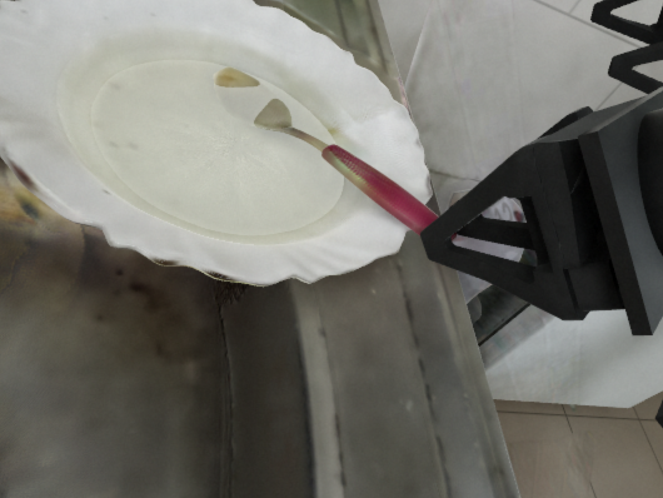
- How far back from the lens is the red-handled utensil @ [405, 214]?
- 27.0cm
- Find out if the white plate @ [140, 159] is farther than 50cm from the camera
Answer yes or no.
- no
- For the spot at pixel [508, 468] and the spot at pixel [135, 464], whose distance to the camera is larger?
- the spot at pixel [135, 464]
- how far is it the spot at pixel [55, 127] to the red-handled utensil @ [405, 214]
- 16.5cm
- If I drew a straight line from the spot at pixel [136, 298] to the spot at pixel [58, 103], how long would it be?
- 13.5cm
